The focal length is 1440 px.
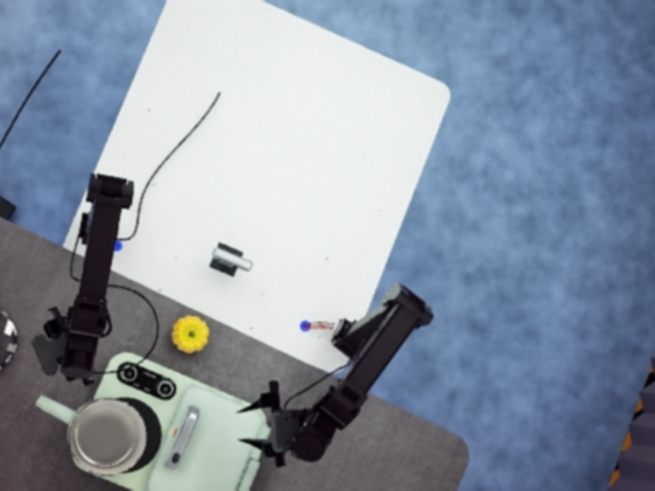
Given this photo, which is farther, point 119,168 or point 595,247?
point 595,247

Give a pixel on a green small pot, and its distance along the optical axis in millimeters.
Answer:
(92, 438), 3049 millimeters

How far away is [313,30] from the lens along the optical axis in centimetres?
328.4

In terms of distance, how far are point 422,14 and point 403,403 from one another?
1110 millimetres

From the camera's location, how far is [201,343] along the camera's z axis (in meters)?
3.124

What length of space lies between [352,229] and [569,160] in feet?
3.816

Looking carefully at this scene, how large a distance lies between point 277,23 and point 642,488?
65.44 inches

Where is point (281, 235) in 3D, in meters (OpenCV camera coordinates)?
(-0.102, -0.023, 3.234)

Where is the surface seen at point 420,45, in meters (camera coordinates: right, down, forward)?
(0.267, -0.572, 4.140)

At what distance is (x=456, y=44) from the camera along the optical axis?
13.661ft

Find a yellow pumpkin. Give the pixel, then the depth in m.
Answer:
(191,341), 3.121 m

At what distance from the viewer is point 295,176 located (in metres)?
3.251

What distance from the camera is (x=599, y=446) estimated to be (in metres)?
4.172

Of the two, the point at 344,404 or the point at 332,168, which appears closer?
the point at 344,404

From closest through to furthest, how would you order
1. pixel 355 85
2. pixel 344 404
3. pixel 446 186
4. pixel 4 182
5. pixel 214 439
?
pixel 344 404
pixel 214 439
pixel 355 85
pixel 4 182
pixel 446 186

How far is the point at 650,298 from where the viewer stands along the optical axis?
13.910 feet

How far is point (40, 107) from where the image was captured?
3887 mm

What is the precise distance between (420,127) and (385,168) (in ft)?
0.422

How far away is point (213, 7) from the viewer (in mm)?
3237
